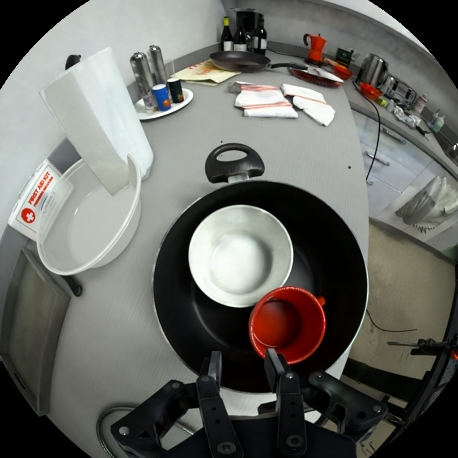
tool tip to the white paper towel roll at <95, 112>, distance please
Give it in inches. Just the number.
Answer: 14.7
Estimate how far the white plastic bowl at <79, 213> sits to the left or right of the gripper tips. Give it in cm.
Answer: left by 36.7
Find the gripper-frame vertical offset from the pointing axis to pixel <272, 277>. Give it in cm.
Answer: up by 5.3
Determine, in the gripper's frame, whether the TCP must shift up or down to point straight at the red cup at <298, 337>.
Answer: down
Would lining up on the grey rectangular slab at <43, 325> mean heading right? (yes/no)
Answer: No.
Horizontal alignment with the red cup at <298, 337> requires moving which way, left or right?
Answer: right
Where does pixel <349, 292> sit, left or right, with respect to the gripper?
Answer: right
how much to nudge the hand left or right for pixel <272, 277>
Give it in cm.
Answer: right by 4.8
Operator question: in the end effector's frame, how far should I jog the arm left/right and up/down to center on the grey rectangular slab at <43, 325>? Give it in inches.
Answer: left by 16.8, down by 3.8
